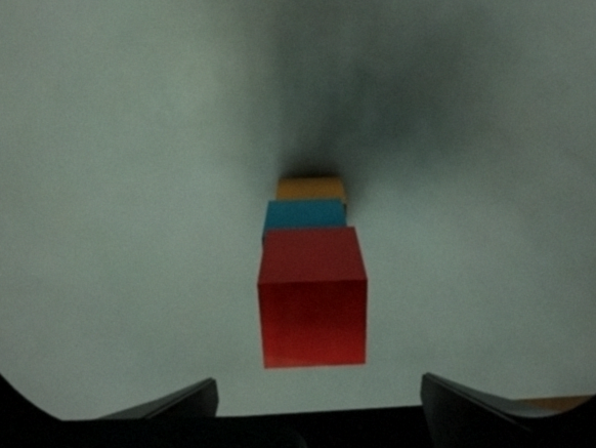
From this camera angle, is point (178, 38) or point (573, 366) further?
point (573, 366)

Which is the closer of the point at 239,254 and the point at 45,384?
the point at 239,254

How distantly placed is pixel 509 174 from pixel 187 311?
24.1 centimetres

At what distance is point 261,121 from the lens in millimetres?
243

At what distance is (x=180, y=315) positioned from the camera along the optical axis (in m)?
0.31

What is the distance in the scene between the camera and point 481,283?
298 mm

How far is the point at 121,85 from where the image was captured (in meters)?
0.23

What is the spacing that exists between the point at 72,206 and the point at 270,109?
143mm

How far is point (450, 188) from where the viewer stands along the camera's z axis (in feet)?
0.86

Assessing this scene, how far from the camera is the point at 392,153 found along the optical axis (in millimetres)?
252

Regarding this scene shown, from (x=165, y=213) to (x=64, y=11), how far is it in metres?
0.13

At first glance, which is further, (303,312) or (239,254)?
(239,254)

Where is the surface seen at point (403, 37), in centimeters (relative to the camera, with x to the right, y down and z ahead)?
(6.1, -10.7, 21.8)

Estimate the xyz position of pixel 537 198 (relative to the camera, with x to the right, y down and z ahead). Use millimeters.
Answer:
(160, -19, 265)

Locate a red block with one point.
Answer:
(331,304)

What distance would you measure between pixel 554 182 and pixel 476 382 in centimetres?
17.5

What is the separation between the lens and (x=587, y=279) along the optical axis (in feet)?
0.97

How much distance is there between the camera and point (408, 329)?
12.52 inches
